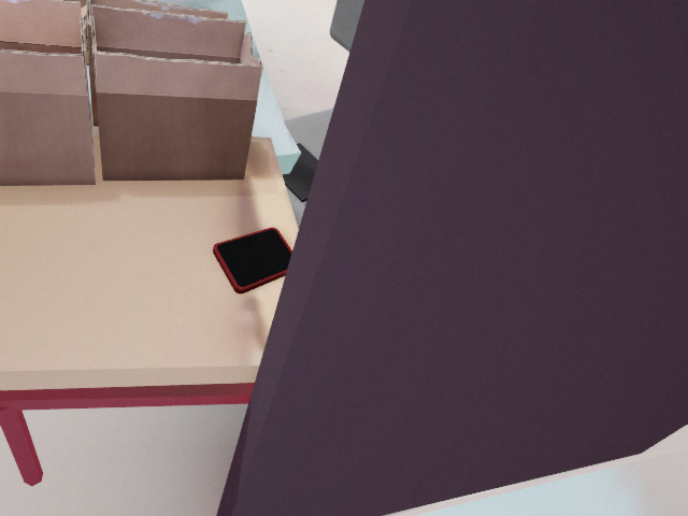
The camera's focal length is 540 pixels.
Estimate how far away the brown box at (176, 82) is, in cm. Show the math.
Physical size ~ 22.2 cm
Edge pixels: (176, 14), (176, 180)
Size in the image = 180 - 14 = 166 px
Depth = focal length * physical size / size in the image = 540 * 22.2 / 166 = 72.2 cm
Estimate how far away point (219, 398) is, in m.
0.856
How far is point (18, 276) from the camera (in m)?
0.623
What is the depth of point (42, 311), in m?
0.603
